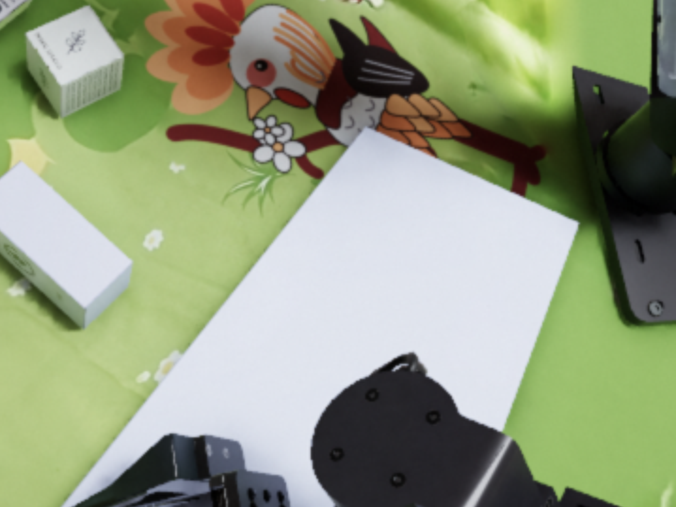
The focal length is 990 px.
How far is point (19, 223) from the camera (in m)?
0.51
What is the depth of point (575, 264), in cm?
61.6
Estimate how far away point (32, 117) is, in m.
0.58
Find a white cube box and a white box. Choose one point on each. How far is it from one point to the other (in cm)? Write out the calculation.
White cube box: at (68, 70), depth ≈ 55.1 cm
White box: at (72, 255), depth ≈ 51.0 cm
Gap across the image ≈ 10.1 cm
Depth gap = 55.1 − 51.0 = 4.1 cm
Straight-line distance = √(gap across the image² + depth gap²) = √(10.1² + 4.1²) = 10.9 cm
